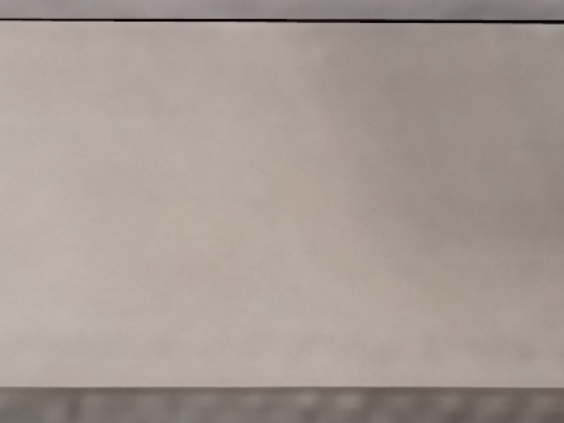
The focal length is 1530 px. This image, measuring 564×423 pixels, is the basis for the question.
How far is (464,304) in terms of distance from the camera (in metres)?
0.144

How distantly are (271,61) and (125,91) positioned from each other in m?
0.016

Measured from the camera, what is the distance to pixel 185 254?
0.149 m

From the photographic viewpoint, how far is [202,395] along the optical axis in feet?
0.441

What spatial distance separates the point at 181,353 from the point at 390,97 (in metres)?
0.036

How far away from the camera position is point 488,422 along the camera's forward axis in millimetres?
131

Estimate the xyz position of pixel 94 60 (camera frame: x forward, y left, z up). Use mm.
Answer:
(163, 20, 16)

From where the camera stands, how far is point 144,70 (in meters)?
0.162

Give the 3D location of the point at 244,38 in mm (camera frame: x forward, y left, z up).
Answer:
(164, 4, 19)

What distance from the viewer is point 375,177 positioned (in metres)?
0.153

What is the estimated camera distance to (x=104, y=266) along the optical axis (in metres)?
0.148

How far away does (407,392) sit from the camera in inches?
5.28

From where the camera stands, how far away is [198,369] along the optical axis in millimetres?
142

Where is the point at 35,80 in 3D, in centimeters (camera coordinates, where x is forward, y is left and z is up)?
(16.2, 2.6, 1.4)
